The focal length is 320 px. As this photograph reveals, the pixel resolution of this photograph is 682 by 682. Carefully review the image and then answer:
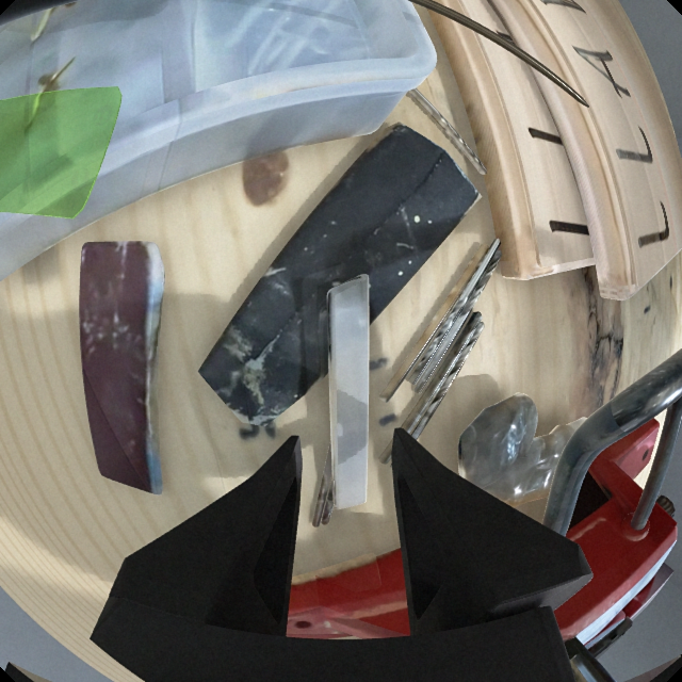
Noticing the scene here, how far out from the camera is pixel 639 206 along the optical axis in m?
0.091

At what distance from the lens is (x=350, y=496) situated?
124mm

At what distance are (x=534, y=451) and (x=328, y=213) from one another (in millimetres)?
130

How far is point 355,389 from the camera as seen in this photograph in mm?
110

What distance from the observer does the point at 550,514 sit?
75 mm

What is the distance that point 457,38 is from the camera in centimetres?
8.8

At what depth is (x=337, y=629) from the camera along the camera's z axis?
127 mm

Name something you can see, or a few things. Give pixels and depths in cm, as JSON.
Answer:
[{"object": "translucent white strip", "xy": [348, 371], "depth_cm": 10.6}, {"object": "green plastic ruler", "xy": [44, 132], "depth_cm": 4.4}, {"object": "wooden sign", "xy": [549, 213], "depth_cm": 10.3}, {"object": "black slab", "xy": [367, 208], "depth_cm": 9.9}, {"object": "maroon strip", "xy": [111, 395], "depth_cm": 10.2}]

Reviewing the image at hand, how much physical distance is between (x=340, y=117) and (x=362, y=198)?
0.028 metres

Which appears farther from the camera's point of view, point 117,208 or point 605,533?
point 605,533

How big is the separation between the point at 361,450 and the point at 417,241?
79 millimetres

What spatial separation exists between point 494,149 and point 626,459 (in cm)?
21.7

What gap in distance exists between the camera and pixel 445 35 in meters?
0.093

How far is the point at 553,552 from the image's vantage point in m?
0.036

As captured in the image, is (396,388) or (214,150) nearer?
(214,150)

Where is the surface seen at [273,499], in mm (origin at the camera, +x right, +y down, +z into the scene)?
(-16, 37, 69)

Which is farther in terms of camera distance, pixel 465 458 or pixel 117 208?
pixel 465 458

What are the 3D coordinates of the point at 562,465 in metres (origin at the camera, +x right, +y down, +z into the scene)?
(0.060, 0.034, 0.070)
